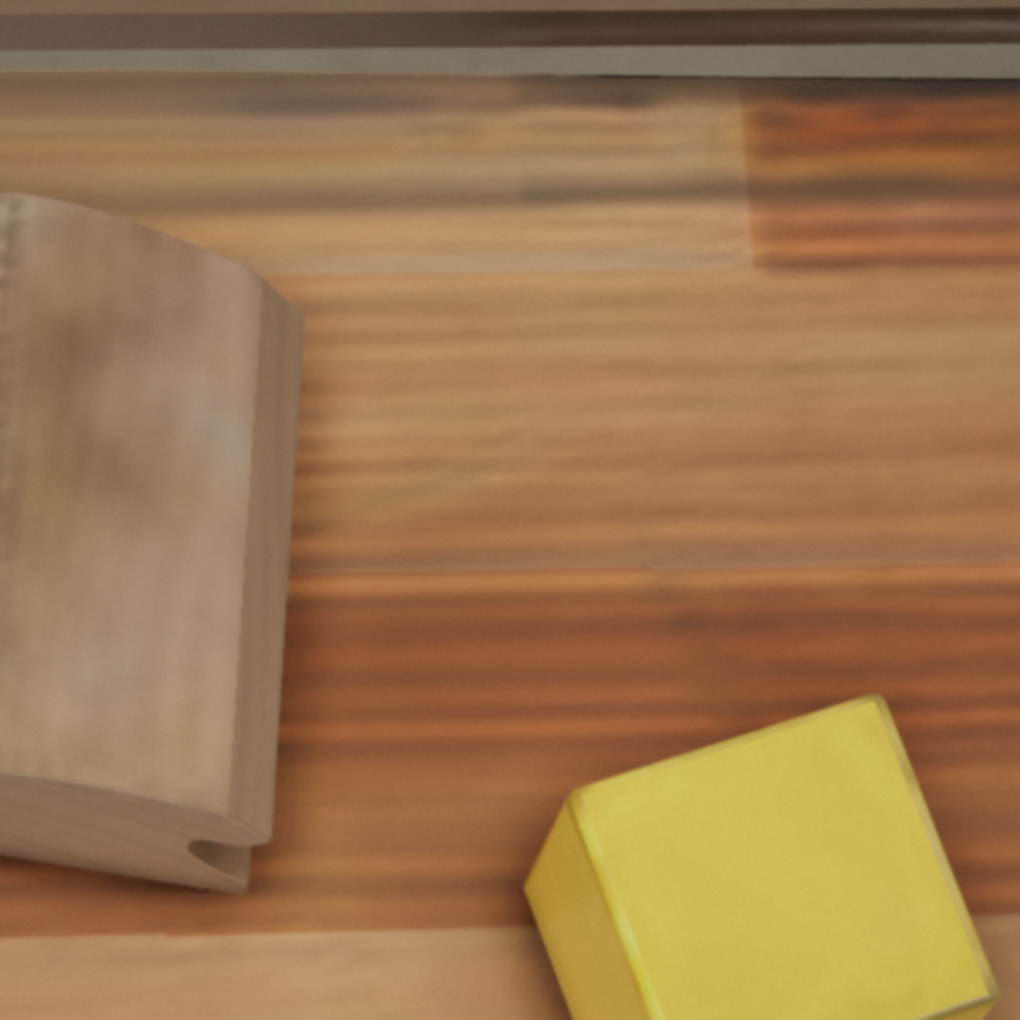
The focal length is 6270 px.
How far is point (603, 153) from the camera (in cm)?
57.1
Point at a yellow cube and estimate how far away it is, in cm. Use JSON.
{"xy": [822, 926], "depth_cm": 52.1}
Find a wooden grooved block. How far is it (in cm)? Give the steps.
Location: (43, 476)
Endpoints: (74, 867), (127, 219)
Size in pixels = √((127 - 74)² + (867 - 219)²) = 650 px
Physical size ≈ 5.6 cm
Distance from the camera = focal length · physical size / size in pixels = 6270 · 5.6 / 650 = 54.0 cm
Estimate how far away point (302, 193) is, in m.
0.568
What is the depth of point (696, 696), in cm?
55.7
